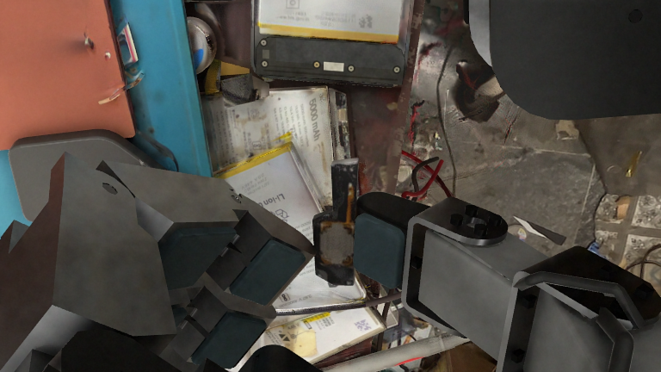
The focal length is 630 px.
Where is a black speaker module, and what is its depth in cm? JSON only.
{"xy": [341, 271], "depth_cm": 22.2}
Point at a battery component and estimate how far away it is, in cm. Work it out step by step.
Location: (256, 88)
Edges: (223, 94), (267, 83)
Size in pixels = √((267 − 223)² + (94 − 83)²) = 45 px
Physical size ≈ 2.2 cm
Depth = focal length × physical size ÷ size in pixels = 630 × 2.2 ÷ 45 = 30.8 cm
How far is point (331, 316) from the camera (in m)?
0.35
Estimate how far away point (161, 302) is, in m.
0.12
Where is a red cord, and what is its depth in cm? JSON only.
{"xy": [426, 186], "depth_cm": 46.7}
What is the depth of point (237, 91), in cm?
30.3
